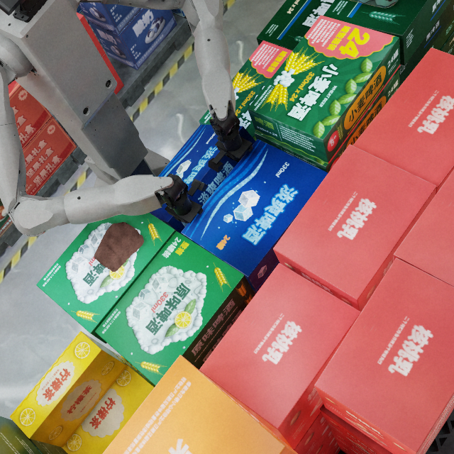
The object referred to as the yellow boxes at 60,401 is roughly 0.41 meters long.
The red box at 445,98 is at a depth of 1.60 meters.
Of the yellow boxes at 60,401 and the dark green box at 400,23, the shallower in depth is the dark green box.
